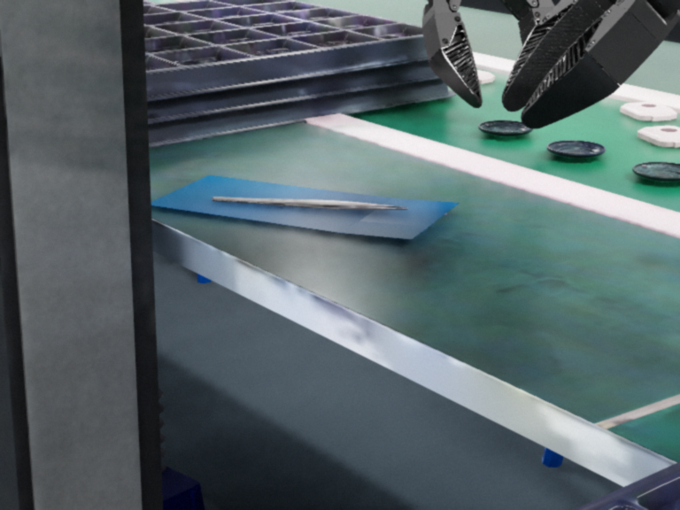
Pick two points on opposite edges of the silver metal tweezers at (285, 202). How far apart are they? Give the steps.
Real size ≈ 13.0 cm
Endpoints: (211, 199), (405, 208)
Size in pixels = √((405 - 211)² + (208 - 199)²) = 194 px
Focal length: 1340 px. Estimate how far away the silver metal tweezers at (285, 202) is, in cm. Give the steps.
Depth = focal length · real size / size in pixels = 1340 · 13.0 / 194 = 89.8 cm
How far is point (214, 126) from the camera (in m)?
1.08
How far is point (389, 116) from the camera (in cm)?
117.1
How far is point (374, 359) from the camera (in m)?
0.70
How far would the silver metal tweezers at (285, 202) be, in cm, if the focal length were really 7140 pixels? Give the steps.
Depth = focal length · real size / size in pixels = 7140 · 13.0 / 194 = 478.5 cm
